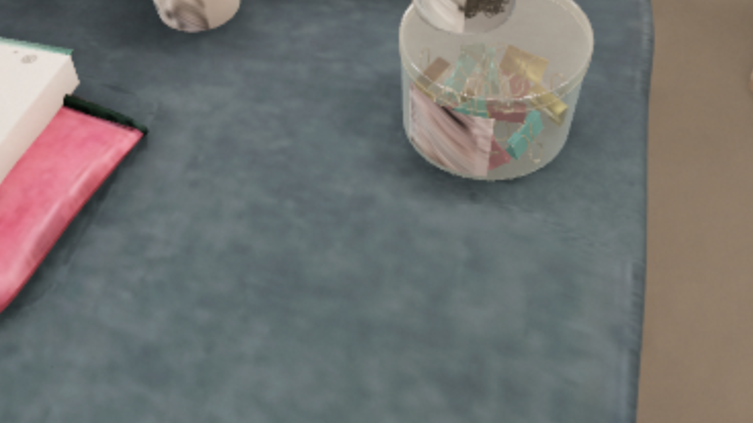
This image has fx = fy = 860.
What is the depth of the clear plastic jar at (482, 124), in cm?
48.7
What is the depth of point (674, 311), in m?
1.268
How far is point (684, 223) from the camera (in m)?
1.364
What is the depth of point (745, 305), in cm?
126.8
